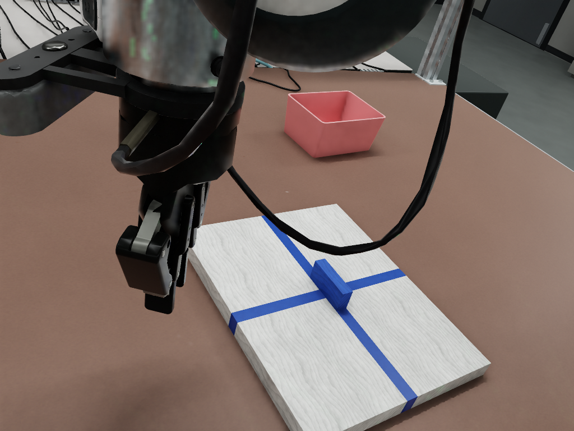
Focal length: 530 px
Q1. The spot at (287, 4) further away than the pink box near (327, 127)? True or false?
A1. false

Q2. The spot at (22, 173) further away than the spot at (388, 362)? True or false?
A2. true

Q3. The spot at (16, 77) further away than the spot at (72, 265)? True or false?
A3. false

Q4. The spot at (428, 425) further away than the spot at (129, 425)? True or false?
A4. true

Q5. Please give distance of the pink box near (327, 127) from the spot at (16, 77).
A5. approximately 619 mm

